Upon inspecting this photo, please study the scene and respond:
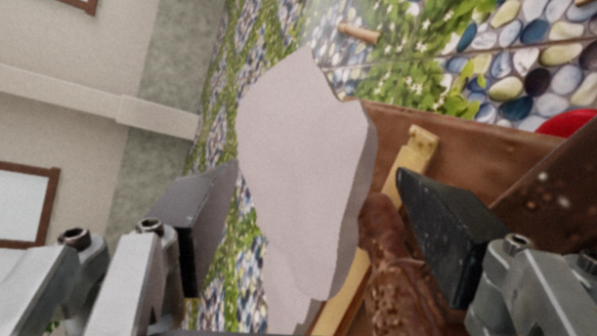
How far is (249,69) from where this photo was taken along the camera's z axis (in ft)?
6.26

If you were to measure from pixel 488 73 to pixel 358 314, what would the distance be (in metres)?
0.56

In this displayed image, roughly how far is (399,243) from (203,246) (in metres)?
0.11

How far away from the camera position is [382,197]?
7.09 inches

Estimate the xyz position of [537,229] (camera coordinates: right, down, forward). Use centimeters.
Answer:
(7.7, 2.0, 11.0)

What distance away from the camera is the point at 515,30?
0.58 m

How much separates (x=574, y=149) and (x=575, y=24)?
1.774 feet

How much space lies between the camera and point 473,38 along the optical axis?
64.7cm

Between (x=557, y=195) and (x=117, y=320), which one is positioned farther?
(x=557, y=195)

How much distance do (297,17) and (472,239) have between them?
1.52 meters

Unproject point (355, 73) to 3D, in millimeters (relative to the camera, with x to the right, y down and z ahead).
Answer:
(161, -267, 975)

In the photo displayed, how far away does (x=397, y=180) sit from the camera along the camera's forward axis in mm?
134

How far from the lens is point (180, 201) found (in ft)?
0.28

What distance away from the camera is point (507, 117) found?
0.56 m

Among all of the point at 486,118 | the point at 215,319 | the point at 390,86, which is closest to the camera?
the point at 486,118

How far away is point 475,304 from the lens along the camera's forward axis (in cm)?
7.6

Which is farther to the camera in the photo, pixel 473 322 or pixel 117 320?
pixel 473 322
